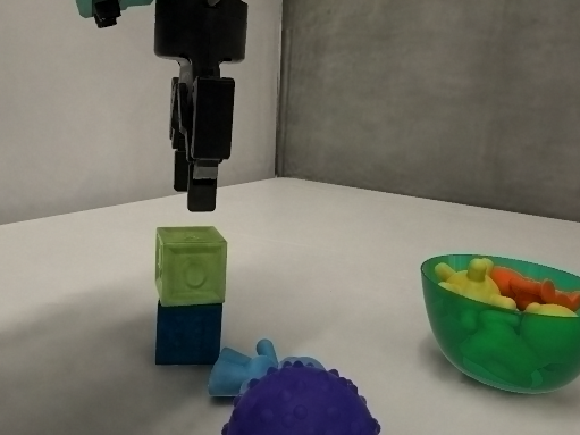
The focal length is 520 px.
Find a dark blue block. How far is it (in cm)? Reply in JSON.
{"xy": [182, 329], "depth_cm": 43.5}
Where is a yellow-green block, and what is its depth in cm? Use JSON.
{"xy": [192, 264], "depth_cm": 42.6}
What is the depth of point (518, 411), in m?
0.397
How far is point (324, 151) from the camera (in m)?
1.469
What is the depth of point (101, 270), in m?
0.657
